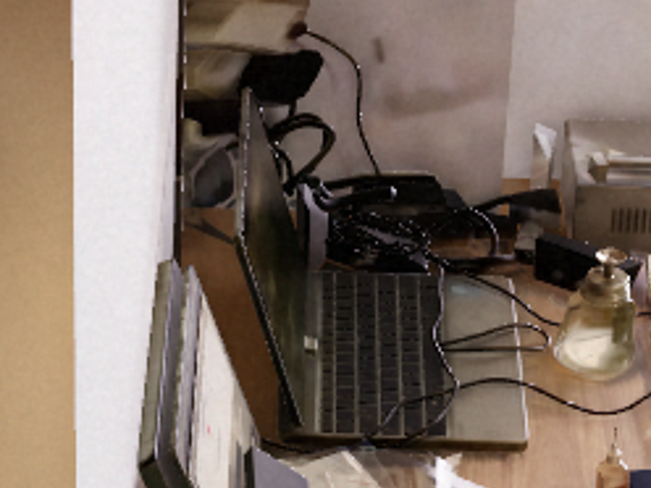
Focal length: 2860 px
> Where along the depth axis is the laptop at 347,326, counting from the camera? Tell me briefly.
Around 2.50 m.
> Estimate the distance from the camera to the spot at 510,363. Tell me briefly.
I'd say 2.46 m.
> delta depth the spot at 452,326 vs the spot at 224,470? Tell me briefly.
Estimated 0.35 m.
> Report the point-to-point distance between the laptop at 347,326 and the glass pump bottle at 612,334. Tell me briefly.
~0.23 m
